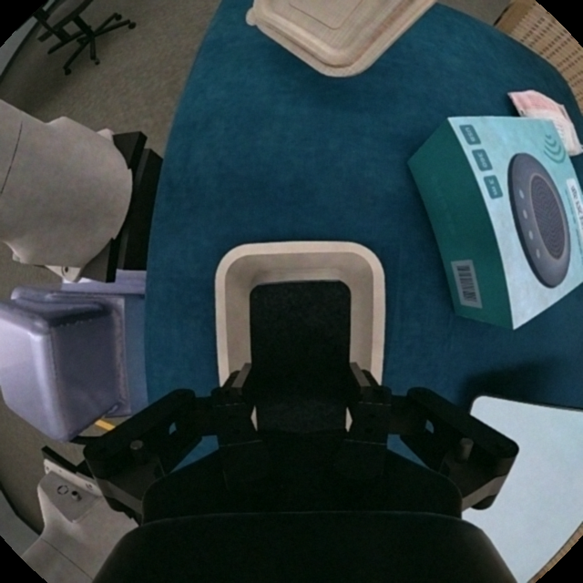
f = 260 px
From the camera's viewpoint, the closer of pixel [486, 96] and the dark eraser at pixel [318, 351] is the dark eraser at pixel [318, 351].
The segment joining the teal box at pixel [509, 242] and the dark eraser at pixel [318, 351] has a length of sixteen centimetres.
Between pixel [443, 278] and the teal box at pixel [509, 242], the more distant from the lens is pixel [443, 278].
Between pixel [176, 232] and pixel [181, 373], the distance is fourteen centimetres.
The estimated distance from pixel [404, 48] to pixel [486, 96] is thirteen centimetres.
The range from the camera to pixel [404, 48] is twenty-one centimetres.
